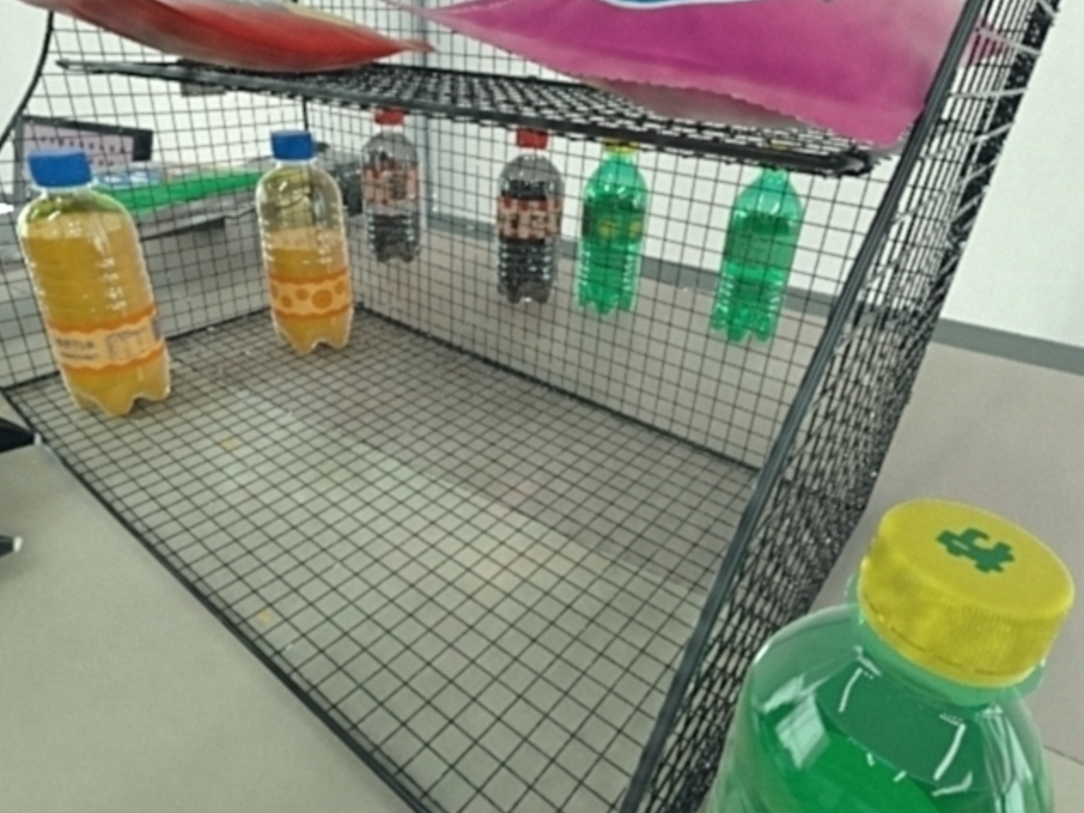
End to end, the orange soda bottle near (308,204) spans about 13.6 cm.
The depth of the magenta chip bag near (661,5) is 16.9 cm.
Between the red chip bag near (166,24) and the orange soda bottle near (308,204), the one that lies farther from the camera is the orange soda bottle.
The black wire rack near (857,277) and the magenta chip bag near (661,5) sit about 8.6 cm from each other.
